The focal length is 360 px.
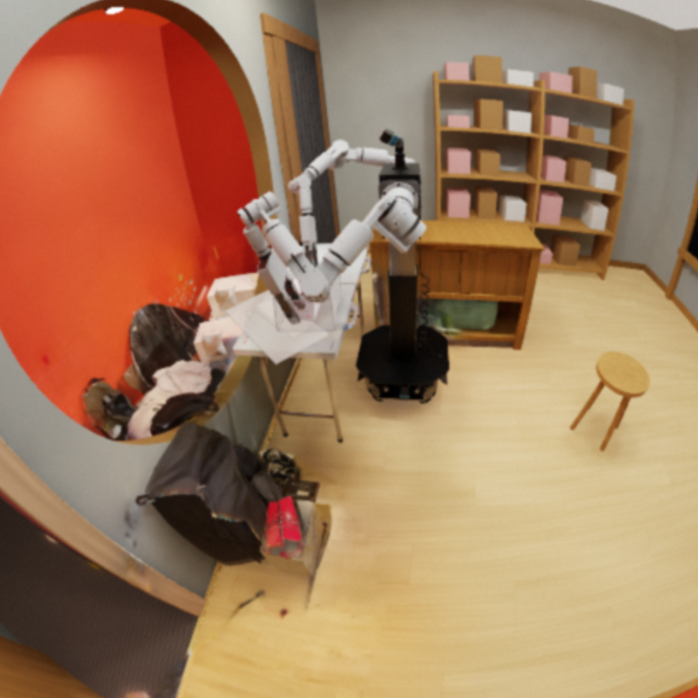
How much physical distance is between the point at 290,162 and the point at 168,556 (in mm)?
2221

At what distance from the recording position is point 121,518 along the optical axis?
2.783ft

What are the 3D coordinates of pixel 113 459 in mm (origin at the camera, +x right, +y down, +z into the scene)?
(-683, 323, 846)

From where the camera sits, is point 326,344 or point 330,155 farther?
point 330,155

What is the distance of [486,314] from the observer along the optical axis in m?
2.258

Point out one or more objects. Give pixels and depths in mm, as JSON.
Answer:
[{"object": "red box", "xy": [275, 540], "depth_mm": 1161}, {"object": "olive backpack", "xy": [101, 405], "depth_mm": 1406}, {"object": "black plastic bag", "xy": [148, 333], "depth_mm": 1830}, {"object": "dark stuffed bag", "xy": [231, 501], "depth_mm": 1107}]

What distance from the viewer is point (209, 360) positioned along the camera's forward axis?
2010 millimetres

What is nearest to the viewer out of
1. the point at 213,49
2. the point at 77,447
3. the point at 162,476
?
the point at 77,447

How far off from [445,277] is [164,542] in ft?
6.599

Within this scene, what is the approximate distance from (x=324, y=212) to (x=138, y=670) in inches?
133.68

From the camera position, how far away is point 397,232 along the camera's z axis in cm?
113.7

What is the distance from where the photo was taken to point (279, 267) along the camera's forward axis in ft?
4.097

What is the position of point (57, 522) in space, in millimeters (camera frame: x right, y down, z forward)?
(-719, 431, 602)

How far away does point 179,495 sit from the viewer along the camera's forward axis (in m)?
0.946

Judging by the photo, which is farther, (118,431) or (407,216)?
(118,431)

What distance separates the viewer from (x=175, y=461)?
1.031 meters

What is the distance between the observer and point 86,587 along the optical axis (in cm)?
118.1

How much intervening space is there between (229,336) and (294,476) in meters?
0.860
